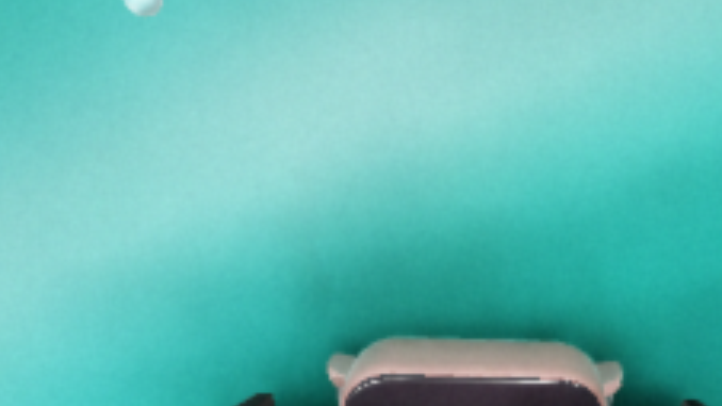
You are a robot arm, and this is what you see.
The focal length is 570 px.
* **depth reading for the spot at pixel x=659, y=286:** 94 mm.
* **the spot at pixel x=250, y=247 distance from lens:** 109 mm.
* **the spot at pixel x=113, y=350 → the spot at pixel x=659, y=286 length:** 104 mm.
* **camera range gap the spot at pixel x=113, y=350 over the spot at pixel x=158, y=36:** 27 mm.
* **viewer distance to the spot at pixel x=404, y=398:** 97 mm.
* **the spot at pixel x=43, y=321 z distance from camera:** 125 mm.
